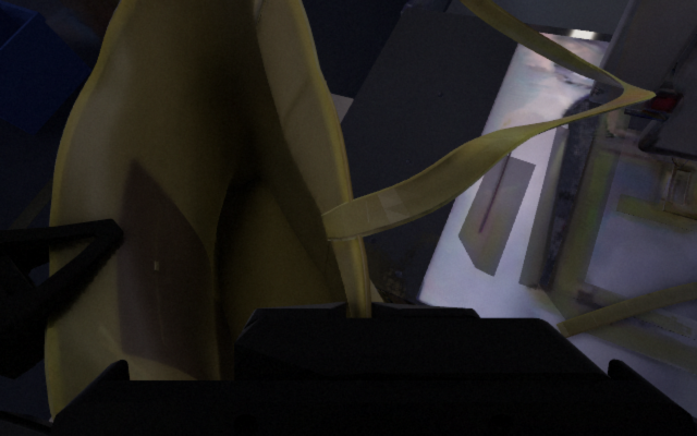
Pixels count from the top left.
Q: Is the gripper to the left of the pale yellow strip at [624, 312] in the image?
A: yep
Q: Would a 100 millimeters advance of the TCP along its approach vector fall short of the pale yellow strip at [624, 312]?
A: yep
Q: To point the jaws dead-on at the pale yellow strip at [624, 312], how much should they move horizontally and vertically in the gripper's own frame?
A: 279 millimeters right / 96 millimeters down
